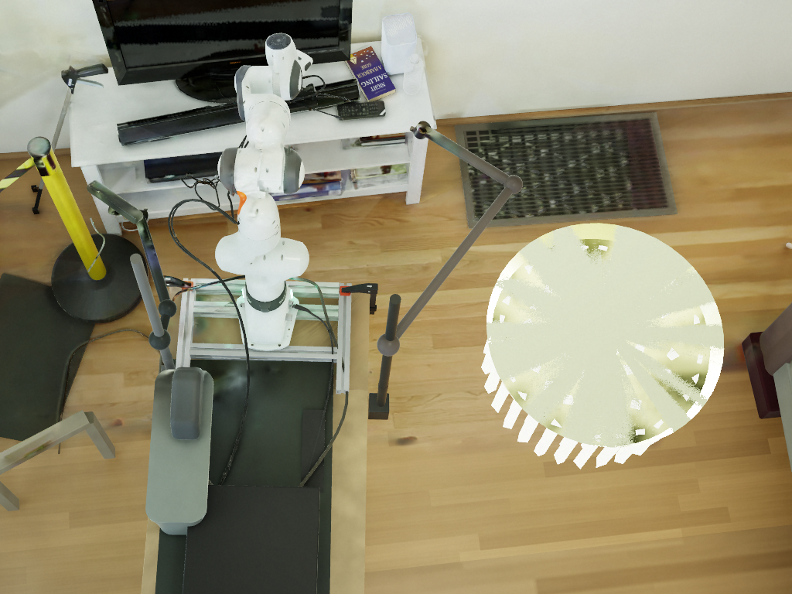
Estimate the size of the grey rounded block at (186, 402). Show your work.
Real size ≈ 20.0 cm
Endpoints: (184, 439), (188, 367)
Size in the image = √((188 − 184)² + (439 − 367)²) = 72 px
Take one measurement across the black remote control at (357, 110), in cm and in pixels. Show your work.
Real size ≈ 16.2 cm
Endpoints: (337, 113), (385, 108)
Size in the image = √((385 − 337)² + (113 − 108)²) = 48 px
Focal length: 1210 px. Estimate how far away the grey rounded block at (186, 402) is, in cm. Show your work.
Distance = focal length × real size ÷ size in the image = 1210 × 20.0 ÷ 72 = 336.1 cm
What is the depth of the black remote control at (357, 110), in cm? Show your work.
Distance = focal length × real size ÷ size in the image = 1210 × 16.2 ÷ 48 = 408.4 cm
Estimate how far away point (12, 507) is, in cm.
412.7
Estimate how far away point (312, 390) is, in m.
3.590
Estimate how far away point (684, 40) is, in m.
4.488
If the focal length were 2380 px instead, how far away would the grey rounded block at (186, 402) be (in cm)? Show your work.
Distance = focal length × real size ÷ size in the image = 2380 × 20.0 ÷ 72 = 661.1 cm
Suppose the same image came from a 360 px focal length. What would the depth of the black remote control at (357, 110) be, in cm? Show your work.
Distance = focal length × real size ÷ size in the image = 360 × 16.2 ÷ 48 = 121.5 cm
